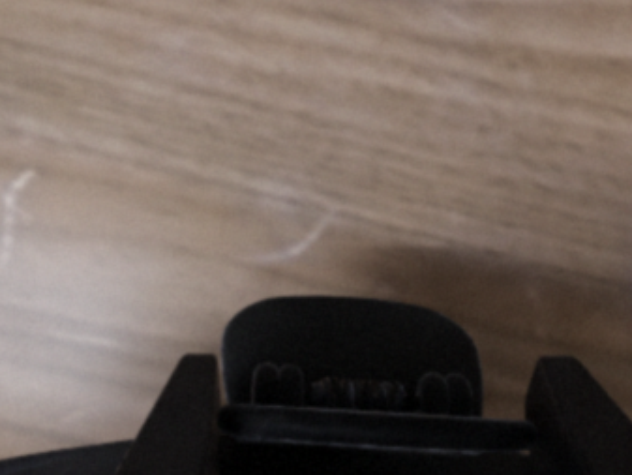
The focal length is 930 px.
Between point [77, 474] and point [137, 290], the greater distance from the camera belongs to point [137, 290].
The camera sees point [126, 367] at a depth of 0.19 meters.
A string stretched from point [285, 59] to point [77, 474] would measure 0.10 meters.
Judging by eye, point [285, 59] is 0.19 meters from the camera.
The estimated distance from point [126, 367] to point [252, 121] is 0.06 meters.
Along the camera's viewing axis, point [233, 25] is 0.19 meters out.
The camera sees point [252, 121] at a depth of 0.19 meters.
